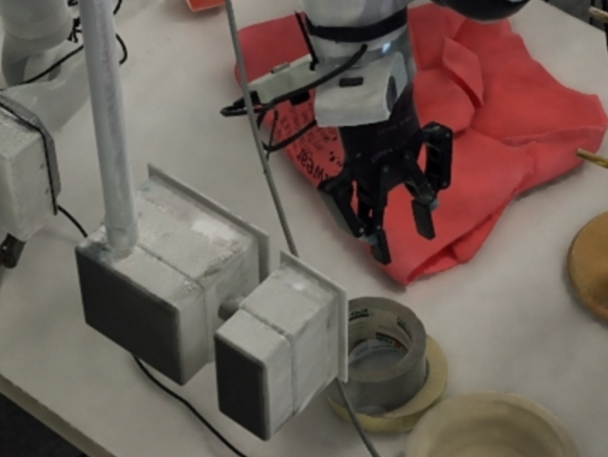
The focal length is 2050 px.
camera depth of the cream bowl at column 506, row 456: 191 cm
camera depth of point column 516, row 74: 223 cm
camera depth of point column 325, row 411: 195 cm
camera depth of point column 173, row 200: 163 cm
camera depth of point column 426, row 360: 196 cm
